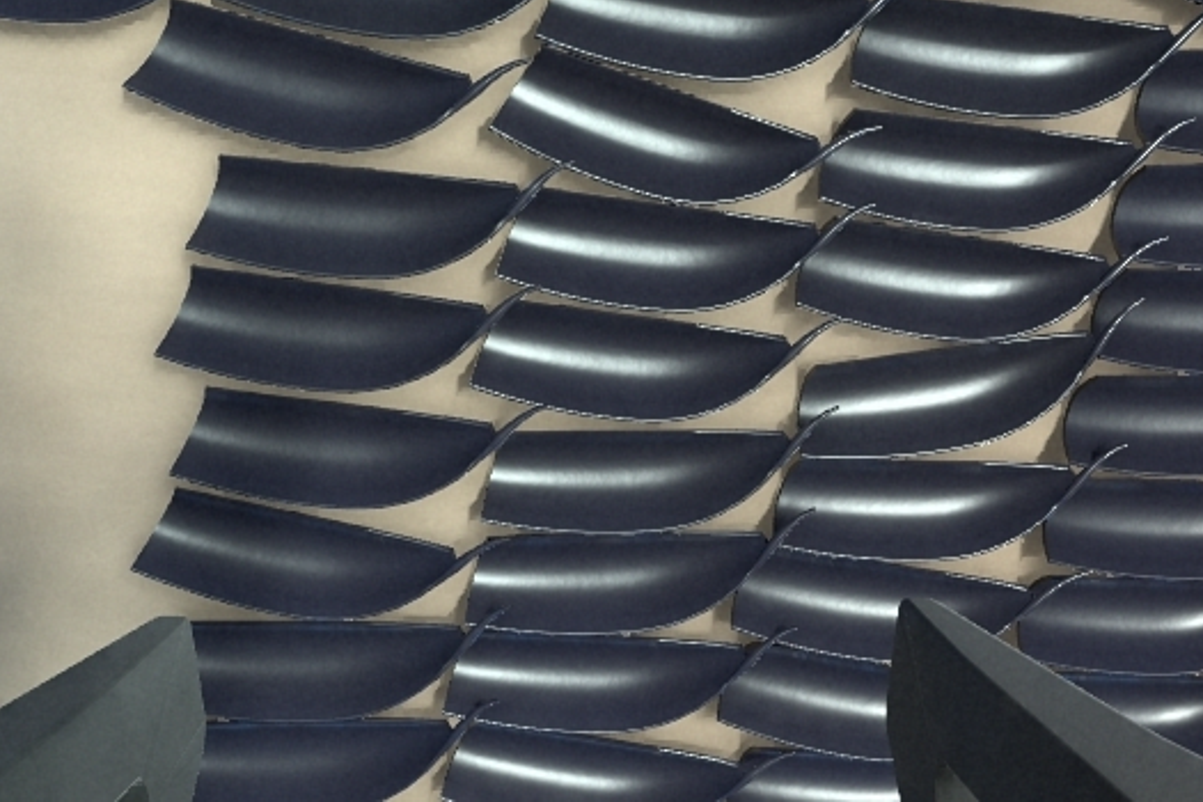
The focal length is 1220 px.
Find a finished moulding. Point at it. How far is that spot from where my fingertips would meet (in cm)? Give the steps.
Where the fingertips would meet: pixel (541, 666), depth ≈ 11.3 cm
Finished moulding: pixel (651, 580), depth ≈ 41.9 cm
Ahead = object depth - fingertip depth = 41.9 - 11.3 = 30.6 cm
Right of the fingertips ≈ 3.0 cm
Down from the fingertips ≈ 6.1 cm
Straight-line distance = sqrt(ahead^2 + right^2 + down^2) = sqrt(30.6^2 + 3.0^2 + 6.1^2) = 31.3 cm
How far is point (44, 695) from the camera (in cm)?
9.0
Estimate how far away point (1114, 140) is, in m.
0.391
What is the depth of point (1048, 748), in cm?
7.7
